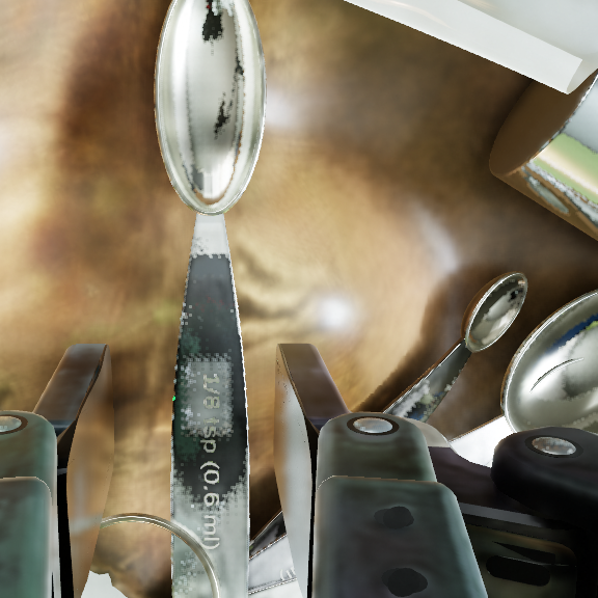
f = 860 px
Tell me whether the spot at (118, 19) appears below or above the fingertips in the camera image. The spot at (118, 19) appears above the fingertips in the camera image.
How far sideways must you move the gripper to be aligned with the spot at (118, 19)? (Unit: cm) 1.3 cm left to line up with the spot at (118, 19).
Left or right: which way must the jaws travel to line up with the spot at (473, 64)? Hmm, right.
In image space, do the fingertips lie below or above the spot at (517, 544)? The fingertips appear above the spot at (517, 544) in the 2D image.
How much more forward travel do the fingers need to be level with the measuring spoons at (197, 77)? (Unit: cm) Something like 2.4 cm.
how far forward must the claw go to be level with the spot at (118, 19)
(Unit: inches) The spot at (118, 19): 1.1 in.
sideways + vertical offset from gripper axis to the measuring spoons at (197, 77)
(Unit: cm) Aligning the claw with the measuring spoons at (197, 77) in the gripper frame takes 0.1 cm right and 5.3 cm up.
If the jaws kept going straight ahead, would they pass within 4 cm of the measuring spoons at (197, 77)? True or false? False
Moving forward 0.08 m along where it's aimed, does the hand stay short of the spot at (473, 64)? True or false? False
